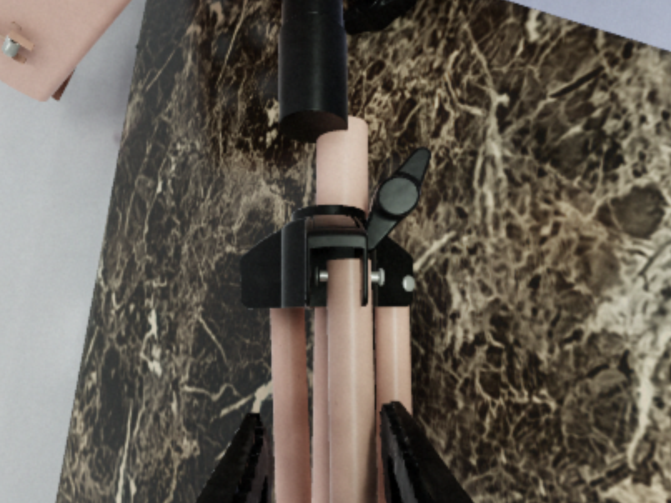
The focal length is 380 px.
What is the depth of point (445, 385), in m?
0.143
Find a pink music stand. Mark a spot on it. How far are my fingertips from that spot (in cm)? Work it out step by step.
Where the fingertips would meet: pixel (327, 418), depth ≈ 10.0 cm
Pink music stand: pixel (315, 255), depth ≈ 11.5 cm
Ahead = object depth − fingertip depth = 11.5 − 10.0 = 1.5 cm
Right of the fingertips ≈ -0.3 cm
Down from the fingertips ≈ -4.3 cm
Straight-line distance = √(ahead² + right² + down²) = √(1.5² + (-0.3)² + (-4.3)²) = 4.6 cm
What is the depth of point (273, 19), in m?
0.226
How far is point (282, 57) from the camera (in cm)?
12.5
